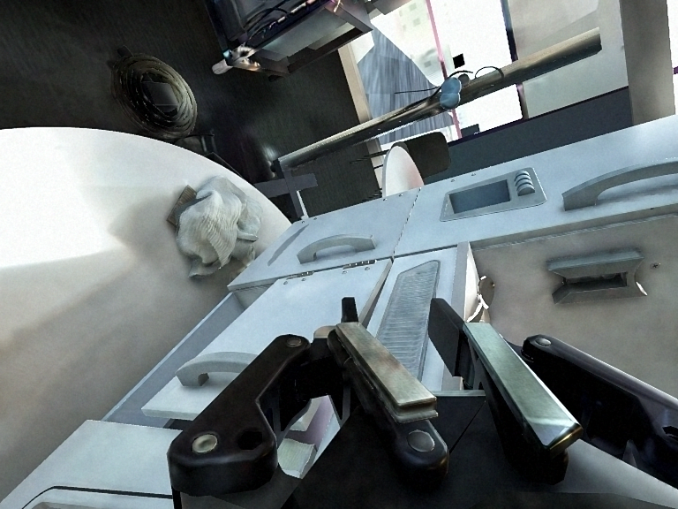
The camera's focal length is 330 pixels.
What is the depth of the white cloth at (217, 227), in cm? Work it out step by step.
Physical size ≈ 14.4 cm
Edges: (198, 188), (233, 258)
Size in the image = sqrt((233 - 198)^2 + (258 - 188)^2) = 78 px
Depth = focal length * physical size / size in the image = 330 * 14.4 / 78 = 60.9 cm
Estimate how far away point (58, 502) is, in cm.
26.1
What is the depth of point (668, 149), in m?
0.37
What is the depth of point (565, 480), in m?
0.07
